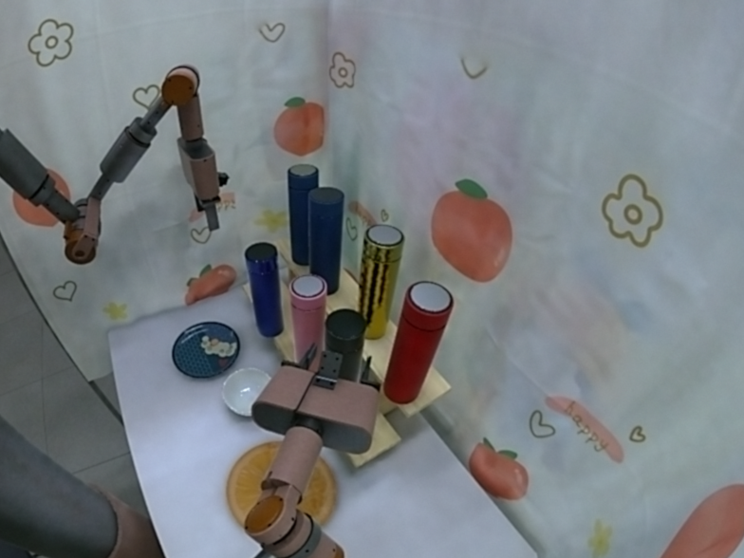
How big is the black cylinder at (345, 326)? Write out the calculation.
True size ≈ 7.0 cm
Edge pixels: (345, 308), (345, 353)
Size in the image = 353 - 308 = 45 px
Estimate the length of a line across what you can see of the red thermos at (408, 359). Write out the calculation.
True size ≈ 6.3 cm
Edge pixels: (390, 353), (430, 366)
Size in the image = sqrt((430 - 390)^2 + (366 - 353)^2) = 42 px
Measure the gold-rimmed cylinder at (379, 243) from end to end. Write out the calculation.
True size ≈ 6.1 cm
Edge pixels: (363, 243), (404, 243)
Size in the image = 404 - 363 = 41 px
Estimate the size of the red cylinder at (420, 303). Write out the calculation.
True size ≈ 6.1 cm
Edge pixels: (404, 298), (450, 314)
Size in the image = sqrt((450 - 404)^2 + (314 - 298)^2) = 49 px
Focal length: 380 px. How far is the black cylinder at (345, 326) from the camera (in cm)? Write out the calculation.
Distance from the camera = focal length * true size / size in the image = 380 * 7.0 / 45 = 59.1 cm
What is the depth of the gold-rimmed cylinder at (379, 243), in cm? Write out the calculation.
Distance from the camera = focal length * true size / size in the image = 380 * 6.1 / 41 = 56.5 cm
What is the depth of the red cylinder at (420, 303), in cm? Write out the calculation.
Distance from the camera = focal length * true size / size in the image = 380 * 6.1 / 49 = 47.3 cm
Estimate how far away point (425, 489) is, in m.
0.65
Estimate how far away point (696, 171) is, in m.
0.24
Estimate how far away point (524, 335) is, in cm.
51.2
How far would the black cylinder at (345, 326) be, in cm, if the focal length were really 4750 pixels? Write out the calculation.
Distance from the camera = focal length * true size / size in the image = 4750 * 7.0 / 45 = 738.9 cm
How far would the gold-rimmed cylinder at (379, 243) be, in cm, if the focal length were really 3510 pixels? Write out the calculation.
Distance from the camera = focal length * true size / size in the image = 3510 * 6.1 / 41 = 522.2 cm
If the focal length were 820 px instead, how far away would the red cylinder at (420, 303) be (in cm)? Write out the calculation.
Distance from the camera = focal length * true size / size in the image = 820 * 6.1 / 49 = 102.1 cm
